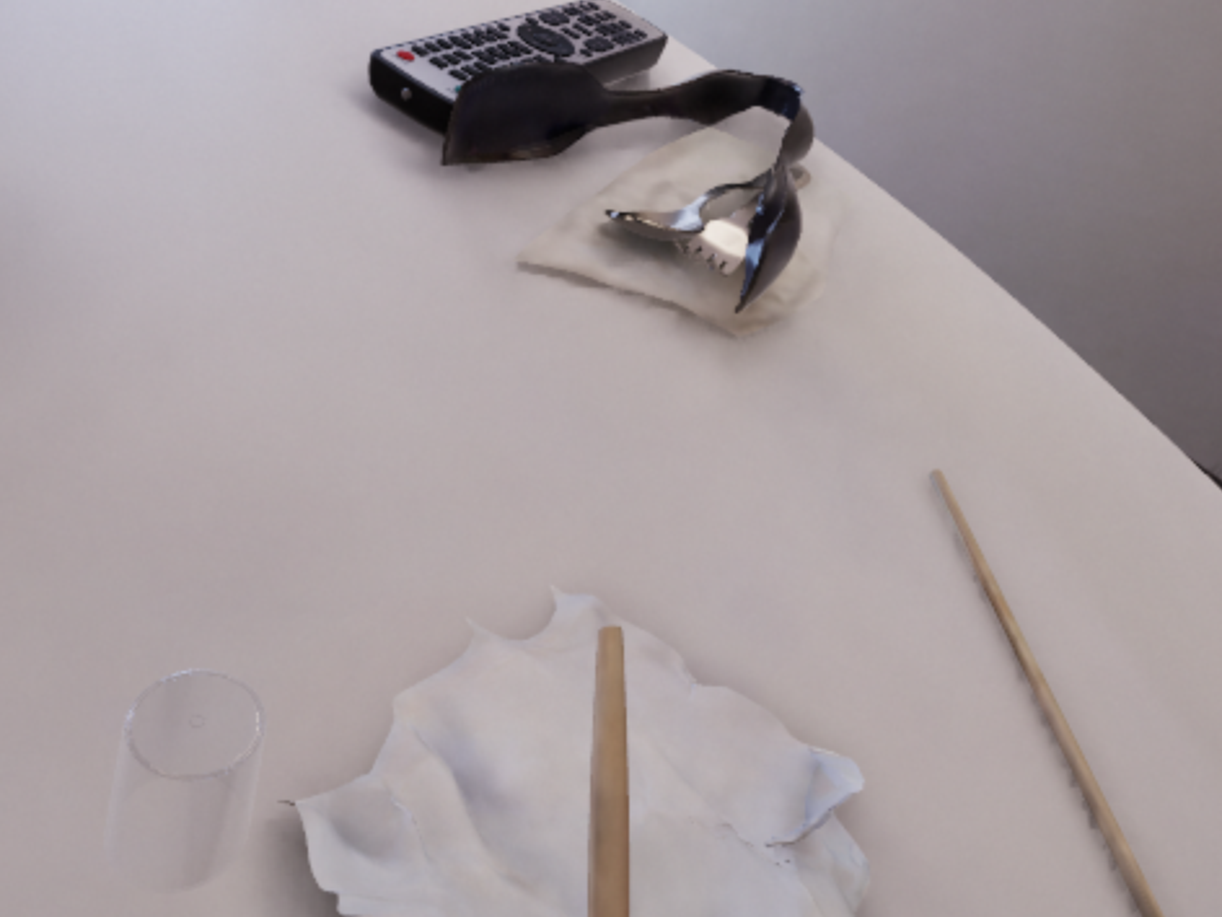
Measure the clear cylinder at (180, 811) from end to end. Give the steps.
Physical size ≈ 4.2 cm
Edge pixels: (166, 893), (205, 668)
Apparent size = √((205 - 166)² + (893 - 668)²) = 228 px
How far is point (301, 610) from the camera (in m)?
0.242
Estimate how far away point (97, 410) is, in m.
0.263
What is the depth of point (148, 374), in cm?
27.9
